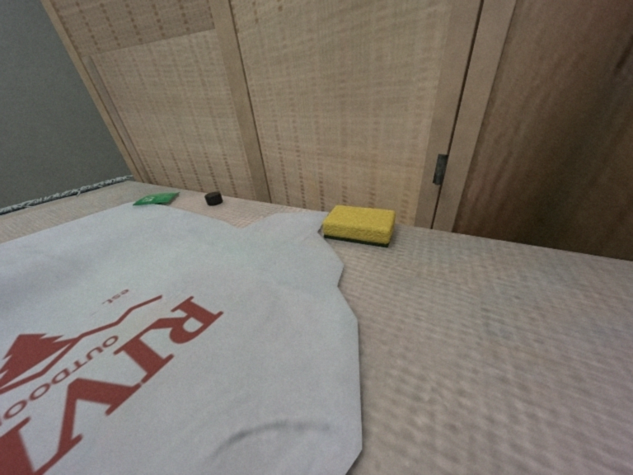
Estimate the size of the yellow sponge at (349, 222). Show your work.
Physical size ~ 9.8 cm
Edges: (324, 219), (393, 229)
Size in the image = sqrt((393 - 324)**2 + (229 - 219)**2) = 70 px
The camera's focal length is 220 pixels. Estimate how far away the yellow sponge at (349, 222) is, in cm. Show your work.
Depth = focal length * physical size / size in the image = 220 * 9.8 / 70 = 30.8 cm
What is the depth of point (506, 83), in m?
0.257
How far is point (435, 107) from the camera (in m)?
0.306
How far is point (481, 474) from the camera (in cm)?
11.7
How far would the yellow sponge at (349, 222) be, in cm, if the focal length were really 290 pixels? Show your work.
Depth = focal length * physical size / size in the image = 290 * 9.8 / 70 = 40.6 cm
